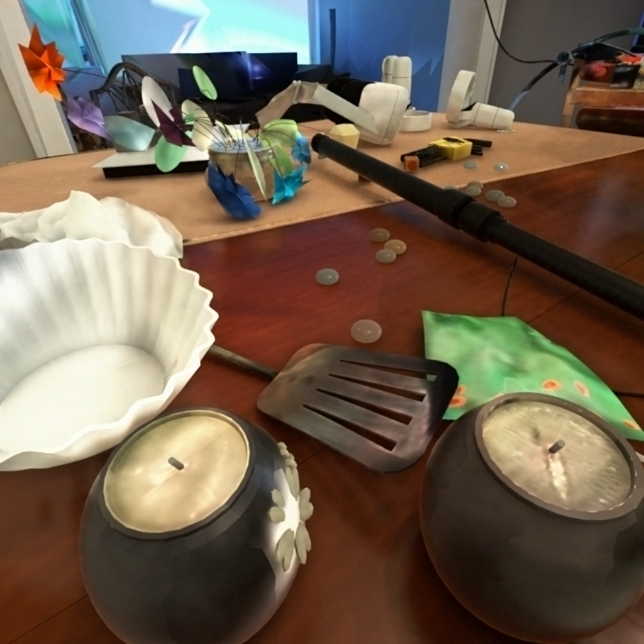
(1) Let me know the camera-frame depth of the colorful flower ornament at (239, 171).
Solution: In this image, the depth of the colorful flower ornament at (239, 171) is roughly 44.2 cm.
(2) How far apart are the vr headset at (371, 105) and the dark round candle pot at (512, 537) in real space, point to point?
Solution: The vr headset at (371, 105) and the dark round candle pot at (512, 537) sit about 68.6 cm from each other.
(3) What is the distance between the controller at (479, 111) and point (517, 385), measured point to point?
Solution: The 3D distance between the controller at (479, 111) and point (517, 385) comes to 77.9 cm.
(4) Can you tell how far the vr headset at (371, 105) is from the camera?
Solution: In camera coordinates, the vr headset at (371, 105) has a depth of 64.7 cm.
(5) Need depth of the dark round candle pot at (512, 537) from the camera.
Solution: The estimated depth of the dark round candle pot at (512, 537) from the camera is 9.4 cm.
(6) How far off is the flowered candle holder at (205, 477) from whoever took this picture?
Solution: Looking through the camera, the flowered candle holder at (205, 477) is about 10.4 cm away.
